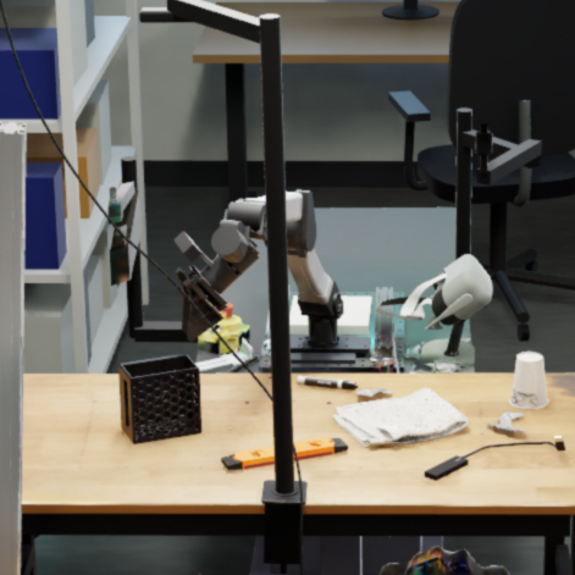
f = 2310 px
Judging from the image, how far is the white cloth seen at column 426, row 409 from the white paper cup seen at column 534, row 392? Report lengths in cm.
21cm
Report the depth value at the black pen holder seen at column 150, row 387. Report lengths in cm.
434cm
I'd like to know the distance between the orange spirit level seen at column 230, row 462 and the black pen holder seen at column 150, row 387. Report lengths in cm.
26cm
Need depth of the orange spirit level seen at column 230, row 462 from the camera. Report lengths in cm.
418cm
